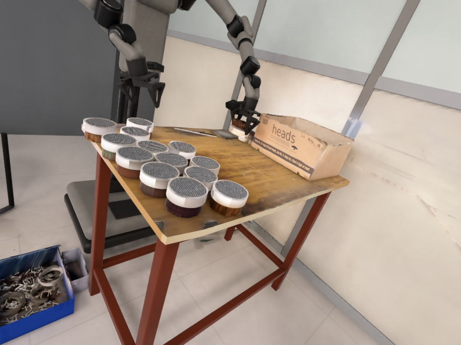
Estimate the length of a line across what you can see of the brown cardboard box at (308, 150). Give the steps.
True size: about 40.8 cm
Endpoints: (256, 129), (342, 164)
Apparent size = sqrt((342 - 256)^2 + (164 - 129)^2) = 93 px
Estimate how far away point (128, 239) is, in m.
1.244
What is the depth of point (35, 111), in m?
2.069
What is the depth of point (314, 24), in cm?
135.0
